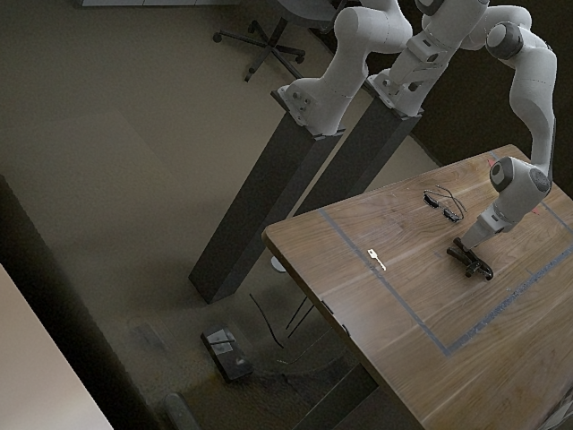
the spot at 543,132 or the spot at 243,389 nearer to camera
The spot at 543,132

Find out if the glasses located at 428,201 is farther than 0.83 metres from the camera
Yes

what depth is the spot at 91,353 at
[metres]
Roughly 2.09 metres

